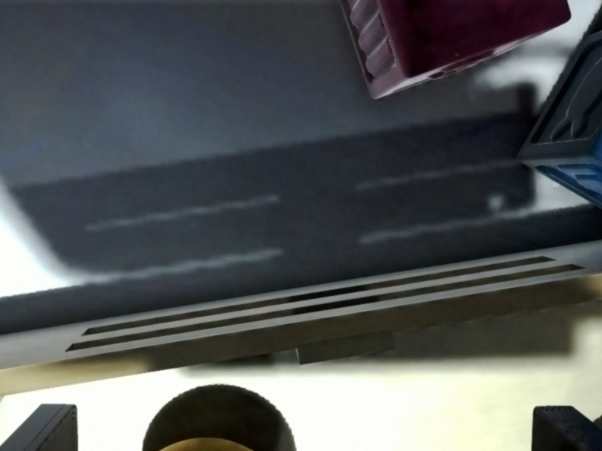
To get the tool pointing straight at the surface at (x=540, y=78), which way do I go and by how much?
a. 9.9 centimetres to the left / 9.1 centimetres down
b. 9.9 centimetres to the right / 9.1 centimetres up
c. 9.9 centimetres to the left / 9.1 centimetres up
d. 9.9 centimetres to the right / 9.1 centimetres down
b
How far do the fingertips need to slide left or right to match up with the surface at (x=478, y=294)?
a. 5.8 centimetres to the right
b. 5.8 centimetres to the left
a
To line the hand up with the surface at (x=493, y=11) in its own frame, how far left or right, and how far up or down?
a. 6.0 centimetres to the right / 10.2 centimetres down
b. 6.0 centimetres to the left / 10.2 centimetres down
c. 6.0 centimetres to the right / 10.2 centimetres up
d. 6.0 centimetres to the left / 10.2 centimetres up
c
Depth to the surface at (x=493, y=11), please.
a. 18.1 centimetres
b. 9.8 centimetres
a
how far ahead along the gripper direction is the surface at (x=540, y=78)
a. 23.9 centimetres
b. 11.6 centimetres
b
